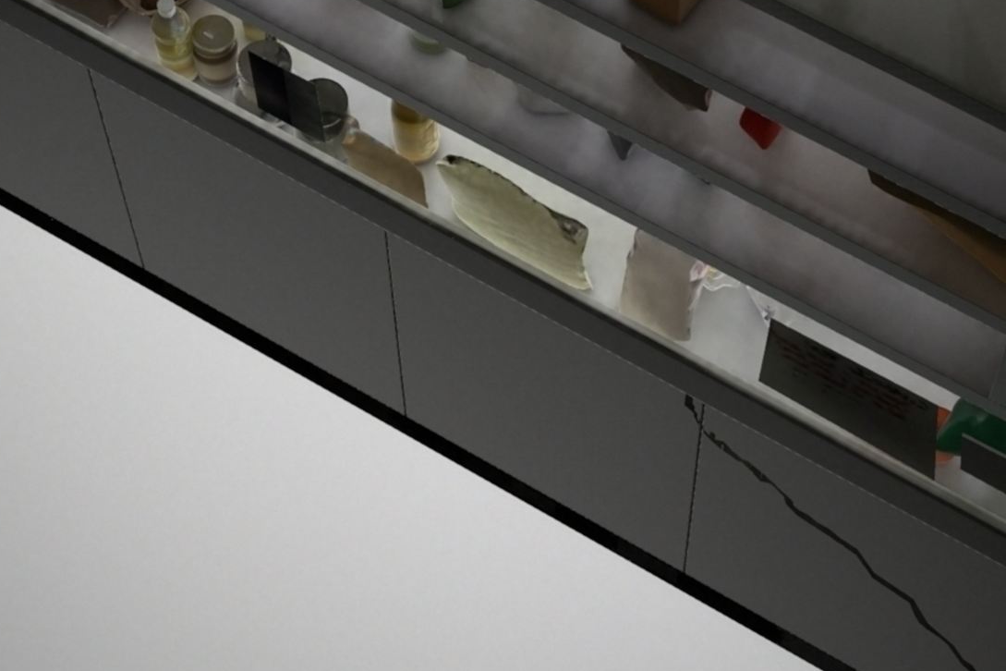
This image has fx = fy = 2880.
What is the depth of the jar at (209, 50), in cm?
469.6
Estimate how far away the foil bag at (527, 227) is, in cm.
458.0
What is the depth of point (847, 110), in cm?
364.5
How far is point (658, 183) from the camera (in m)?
4.150
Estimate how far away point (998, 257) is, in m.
3.698
